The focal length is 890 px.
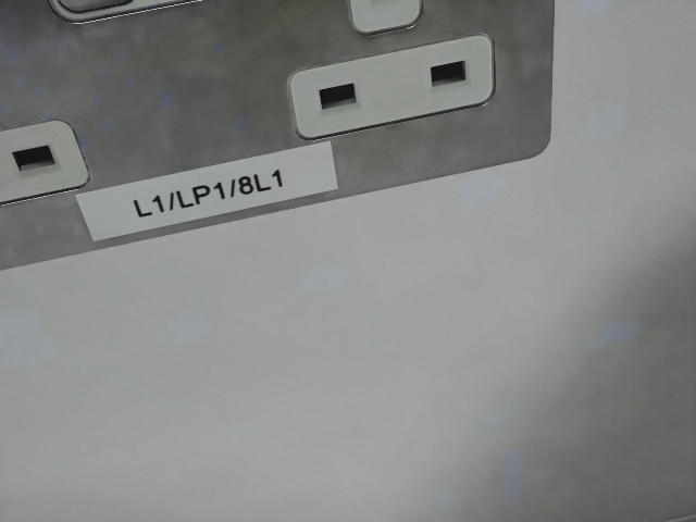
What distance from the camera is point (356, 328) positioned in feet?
0.70

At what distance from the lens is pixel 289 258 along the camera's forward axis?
19.7cm

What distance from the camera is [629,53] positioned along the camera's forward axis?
18.1 cm

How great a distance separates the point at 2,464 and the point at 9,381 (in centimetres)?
2.9

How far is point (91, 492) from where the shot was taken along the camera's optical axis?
0.23 m

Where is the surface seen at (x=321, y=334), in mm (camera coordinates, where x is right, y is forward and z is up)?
(-6, 214, -18)

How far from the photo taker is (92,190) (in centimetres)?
17.5

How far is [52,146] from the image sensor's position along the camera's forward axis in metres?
0.17

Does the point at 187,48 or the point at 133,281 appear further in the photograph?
the point at 133,281

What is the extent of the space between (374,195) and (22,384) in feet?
0.30

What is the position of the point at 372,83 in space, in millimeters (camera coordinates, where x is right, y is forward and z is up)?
(5, 172, 34)

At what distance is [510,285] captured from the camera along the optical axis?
0.21 metres

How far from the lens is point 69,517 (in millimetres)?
238

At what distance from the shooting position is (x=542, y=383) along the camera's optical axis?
0.24 meters

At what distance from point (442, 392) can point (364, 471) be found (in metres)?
0.04

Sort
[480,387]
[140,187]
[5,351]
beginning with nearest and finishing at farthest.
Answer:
[140,187], [5,351], [480,387]

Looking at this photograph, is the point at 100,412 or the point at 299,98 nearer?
the point at 299,98

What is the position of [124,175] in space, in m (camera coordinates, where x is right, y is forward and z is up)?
(-0.044, 0.174, 0.017)

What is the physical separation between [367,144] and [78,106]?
5.6cm

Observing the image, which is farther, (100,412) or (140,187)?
(100,412)

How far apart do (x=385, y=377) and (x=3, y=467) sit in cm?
9.7

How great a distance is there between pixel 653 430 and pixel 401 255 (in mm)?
111

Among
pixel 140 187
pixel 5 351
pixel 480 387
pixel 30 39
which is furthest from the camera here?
pixel 480 387
